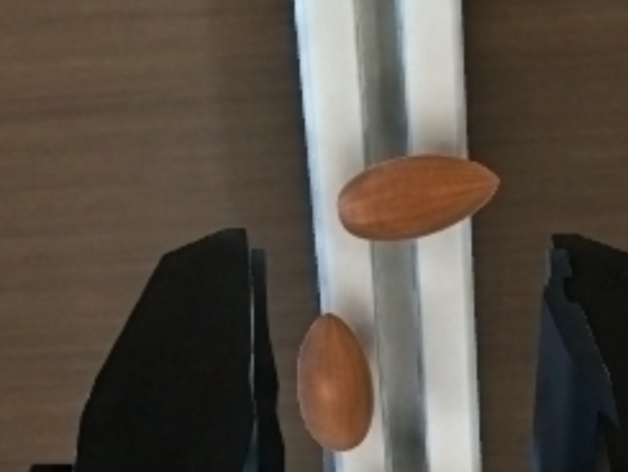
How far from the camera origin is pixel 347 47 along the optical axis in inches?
8.20

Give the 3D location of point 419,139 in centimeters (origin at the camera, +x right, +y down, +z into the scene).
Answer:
(1.3, -1.2, 21.4)

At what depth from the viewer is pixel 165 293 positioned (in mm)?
176

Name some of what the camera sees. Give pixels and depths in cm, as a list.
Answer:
- brown almond (401, 209): 21.1 cm

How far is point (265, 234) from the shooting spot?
0.808 ft

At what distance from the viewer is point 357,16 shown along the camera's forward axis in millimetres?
212

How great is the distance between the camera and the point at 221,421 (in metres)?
0.15

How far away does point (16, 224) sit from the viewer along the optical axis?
0.805ft

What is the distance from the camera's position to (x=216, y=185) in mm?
242

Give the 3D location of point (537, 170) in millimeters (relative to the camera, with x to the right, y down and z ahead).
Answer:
(31, -9, 242)

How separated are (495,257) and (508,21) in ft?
0.12

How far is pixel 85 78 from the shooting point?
234 millimetres
